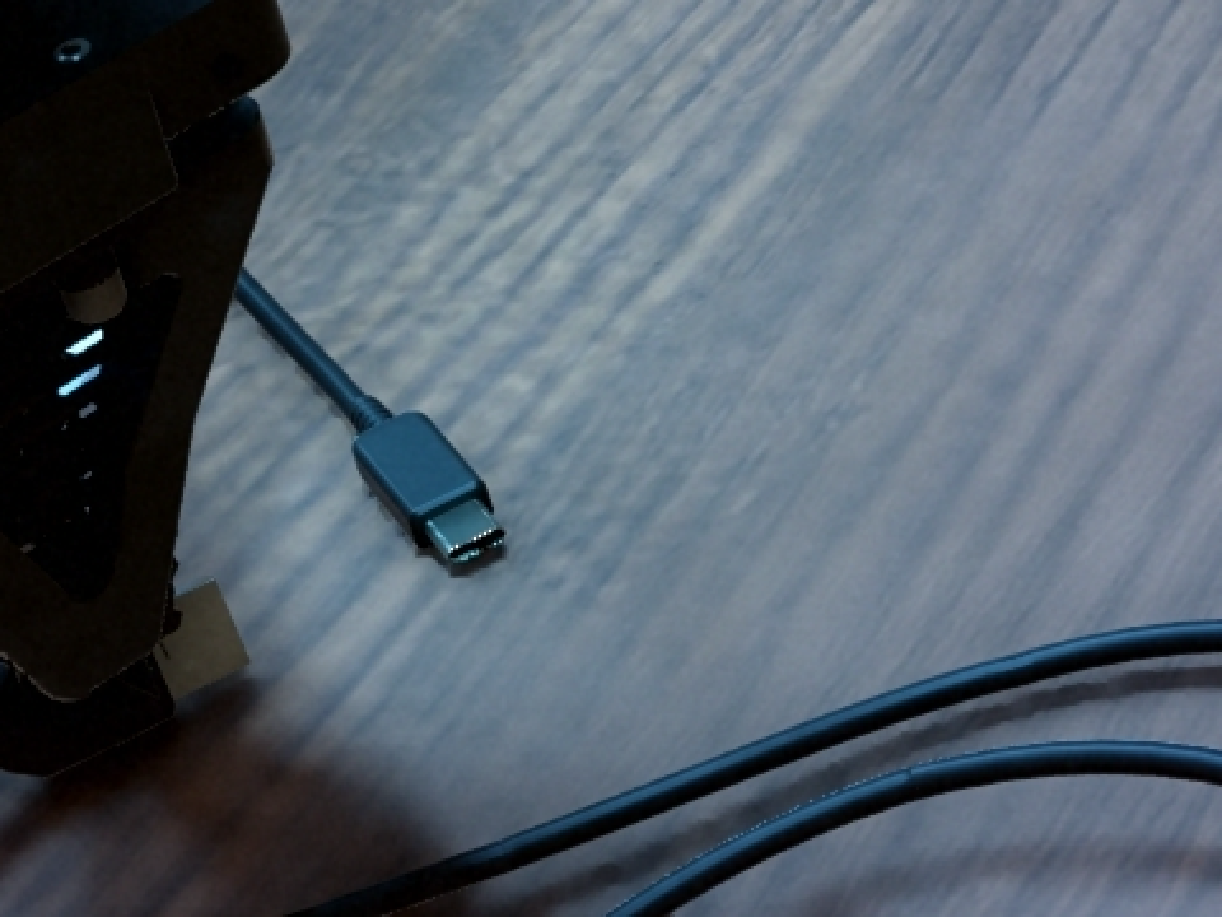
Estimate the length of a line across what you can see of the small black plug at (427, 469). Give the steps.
Actual size ≈ 1.2 cm
Opposite edges: (385, 506), (454, 448)
Size in the image = √((454 - 385)² + (506 - 448)²) = 90 px
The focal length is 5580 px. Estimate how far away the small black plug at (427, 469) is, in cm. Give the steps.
Distance = focal length × actual size / size in the image = 5580 × 1.2 / 90 = 74.4 cm
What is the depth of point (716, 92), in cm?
78.1
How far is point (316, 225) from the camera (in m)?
0.78
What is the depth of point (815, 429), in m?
0.71
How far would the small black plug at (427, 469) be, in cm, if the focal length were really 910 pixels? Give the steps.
Distance = focal length × actual size / size in the image = 910 × 1.2 / 90 = 12.1 cm
